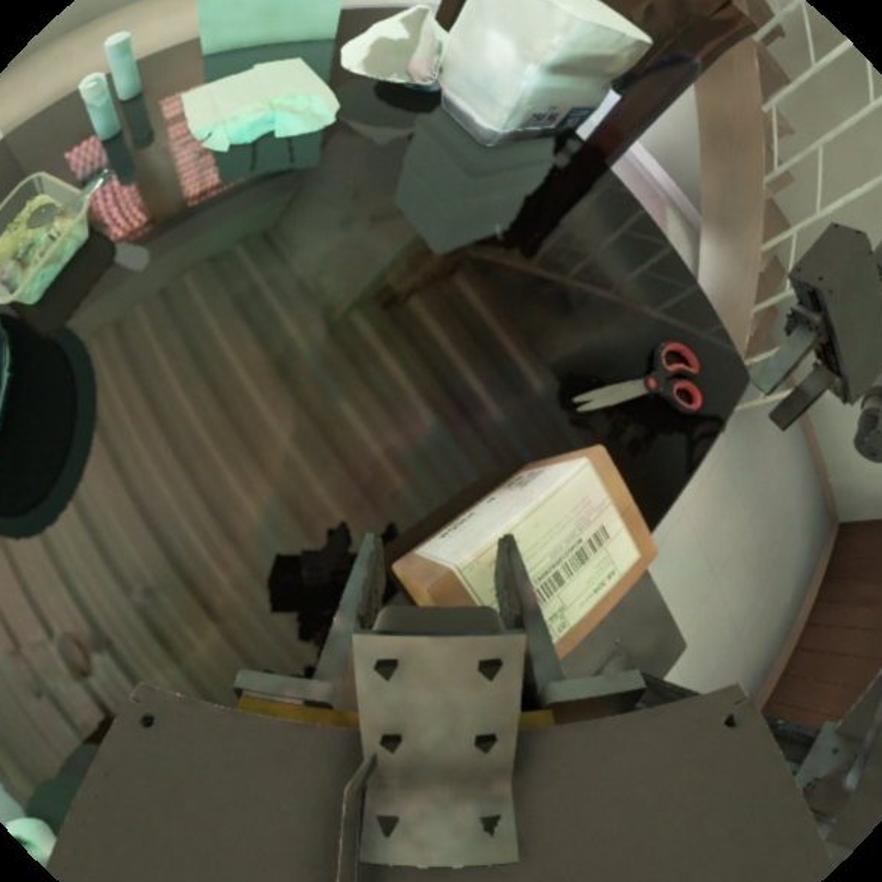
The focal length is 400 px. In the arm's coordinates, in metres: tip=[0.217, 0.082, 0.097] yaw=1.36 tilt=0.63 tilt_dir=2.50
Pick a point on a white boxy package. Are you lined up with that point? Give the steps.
White boxy package: pixel (557, 38)
Spot straight below the gripper: (391, 541)
Offset right in the image ≈ 0.089 m
Offset up in the image ≈ 0.396 m
Image right, in the arm's axes = (cos(yaw), sin(yaw)) = (cos(1.36), sin(1.36)) = (0.209, 0.978)
Image up, in the arm's axes = (-sin(yaw), cos(yaw)) = (-0.978, 0.209)
Move = offset right × image right + offset up × image up = 0.089 × (0.209, 0.978) + 0.396 × (-0.978, 0.209) = (-0.369, 0.170) m
Target = tip + move = (0.217, 0.082) + (-0.369, 0.170) = (-0.152, 0.252) m
Distance to move = √((-0.369)² + 0.170²) = 0.406 m
Lined up (within 0.02 m)? 0.406 ≥ 0.02, so no
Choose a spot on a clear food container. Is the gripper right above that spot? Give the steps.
Clear food container: pixel (41, 272)
Spot straight below the gripper: (391, 541)
Offset right in the image ≈ -0.315 m
Offset up in the image ≈ 0.192 m
Image right, in the arm's axes = (cos(yaw), sin(yaw)) = (cos(1.36), sin(1.36)) = (0.209, 0.978)
Image up, in the arm's axes = (-sin(yaw), cos(yaw)) = (-0.978, 0.209)
Move = offset right × image right + offset up × image up = -0.315 × (0.209, 0.978) + 0.192 × (-0.978, 0.209) = (-0.254, -0.268) m
Target = tip + move = (0.217, 0.082) + (-0.254, -0.268) = (-0.037, -0.186) m
Distance to move = √((-0.254)² + (-0.268)²) = 0.369 m
Lined up (within 0.02 m)? 0.369 ≥ 0.02, so no
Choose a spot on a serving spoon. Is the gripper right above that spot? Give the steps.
Serving spoon: pixel (85, 193)
Spot straight below the gripper: (391, 541)
Offset right in the image ≈ -0.284 m
Offset up in the image ≈ 0.256 m
Image right, in the arm's axes = (cos(yaw), sin(yaw)) = (cos(1.36), sin(1.36)) = (0.209, 0.978)
Image up, in the arm's axes = (-sin(yaw), cos(yaw)) = (-0.978, 0.209)
Move = offset right × image right + offset up × image up = -0.284 × (0.209, 0.978) + 0.256 × (-0.978, 0.209) = (-0.310, -0.224) m
Target = tip + move = (0.217, 0.082) + (-0.310, -0.224) = (-0.093, -0.142) m
Distance to move = √((-0.310)² + (-0.224)²) = 0.382 m
Lined up (within 0.02 m)? 0.382 ≥ 0.02, so no
